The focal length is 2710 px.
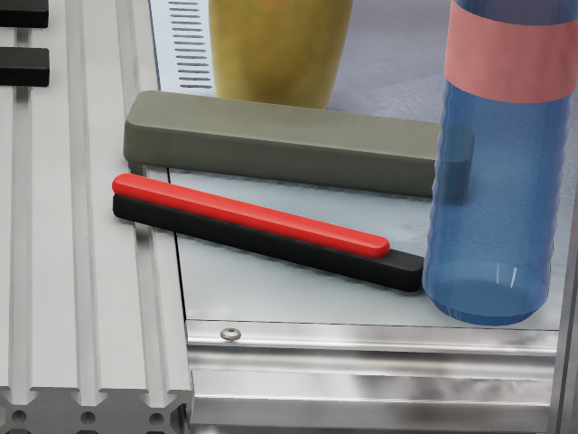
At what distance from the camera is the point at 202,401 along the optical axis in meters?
1.18

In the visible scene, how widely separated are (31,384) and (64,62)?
1.250ft

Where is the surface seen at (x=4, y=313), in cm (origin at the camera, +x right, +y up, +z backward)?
(-13.0, -4.4, -124.2)

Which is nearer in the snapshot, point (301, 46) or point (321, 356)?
point (321, 356)

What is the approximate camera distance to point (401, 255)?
4.255 ft

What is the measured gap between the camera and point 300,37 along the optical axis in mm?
1432

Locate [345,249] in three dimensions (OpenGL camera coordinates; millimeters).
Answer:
(27, -15, -1295)

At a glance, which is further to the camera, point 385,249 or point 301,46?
point 301,46

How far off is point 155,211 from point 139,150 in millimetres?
76

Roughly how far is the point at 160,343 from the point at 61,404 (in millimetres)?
75

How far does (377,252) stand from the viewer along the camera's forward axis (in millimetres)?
1290

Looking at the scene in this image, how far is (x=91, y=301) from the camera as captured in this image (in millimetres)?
1278

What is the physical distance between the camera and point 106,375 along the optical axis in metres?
1.19

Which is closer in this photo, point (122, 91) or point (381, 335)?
point (381, 335)

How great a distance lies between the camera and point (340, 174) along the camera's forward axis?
4.560ft

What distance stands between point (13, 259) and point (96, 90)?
8.00 inches

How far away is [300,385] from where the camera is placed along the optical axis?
3.928 ft
